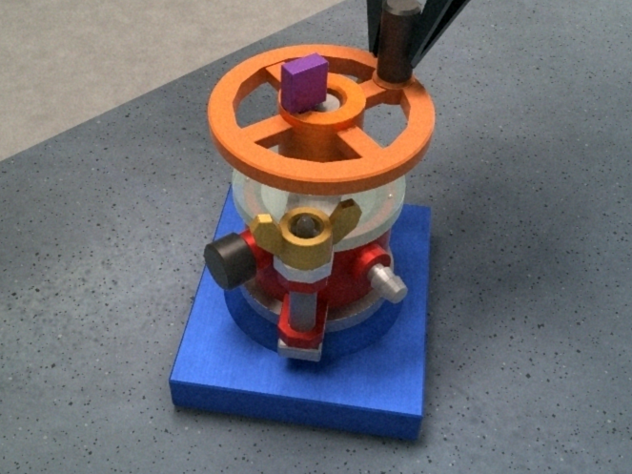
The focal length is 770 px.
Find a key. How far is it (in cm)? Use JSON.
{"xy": [300, 87], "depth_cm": 30.9}
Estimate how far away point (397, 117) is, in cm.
55.4
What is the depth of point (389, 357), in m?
0.377
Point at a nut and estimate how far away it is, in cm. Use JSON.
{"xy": [329, 232], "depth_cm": 31.0}
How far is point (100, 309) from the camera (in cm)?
42.6
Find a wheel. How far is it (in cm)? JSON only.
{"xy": [341, 147], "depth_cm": 31.7}
